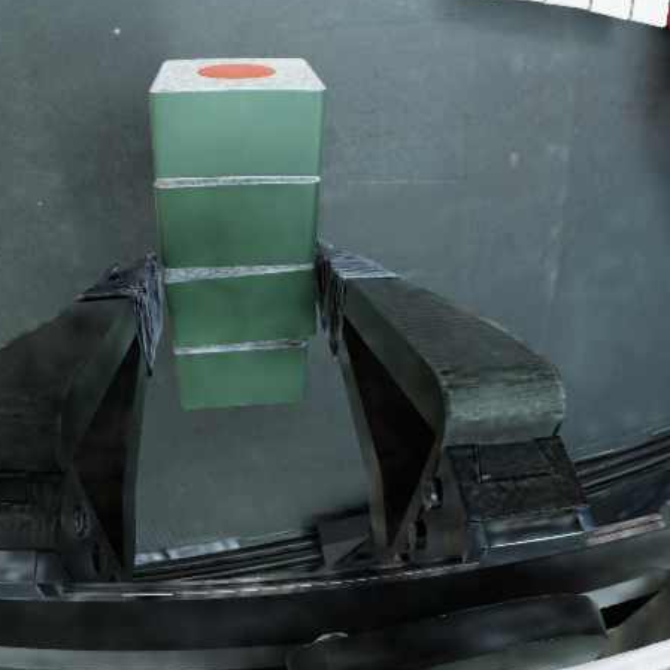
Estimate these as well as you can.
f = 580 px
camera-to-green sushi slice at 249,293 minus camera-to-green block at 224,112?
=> approx. 1.1 inches
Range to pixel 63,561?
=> approx. 2.5 inches
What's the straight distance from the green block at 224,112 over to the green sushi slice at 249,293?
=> approx. 1.8 inches
